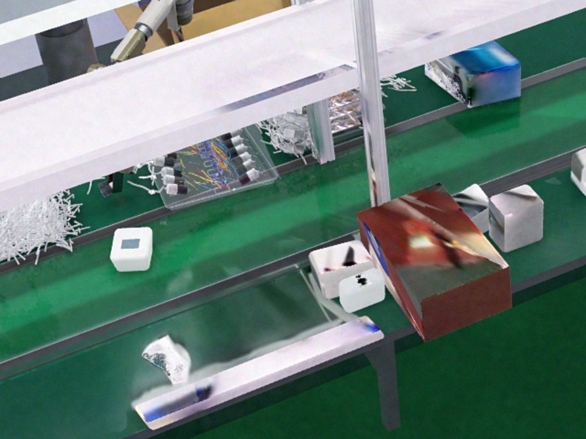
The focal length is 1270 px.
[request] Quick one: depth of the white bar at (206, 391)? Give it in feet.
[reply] 9.1 feet
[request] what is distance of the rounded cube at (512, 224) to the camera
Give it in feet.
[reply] 9.8 feet
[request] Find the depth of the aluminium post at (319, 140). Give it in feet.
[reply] 10.8 feet
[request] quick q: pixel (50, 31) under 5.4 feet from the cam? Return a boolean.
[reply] false
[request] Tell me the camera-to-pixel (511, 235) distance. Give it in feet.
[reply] 9.8 feet
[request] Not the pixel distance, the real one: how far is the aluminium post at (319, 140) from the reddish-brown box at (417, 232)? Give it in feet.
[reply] 1.6 feet
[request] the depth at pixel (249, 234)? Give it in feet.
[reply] 10.5 feet
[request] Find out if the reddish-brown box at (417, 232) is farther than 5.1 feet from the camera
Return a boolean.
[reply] true
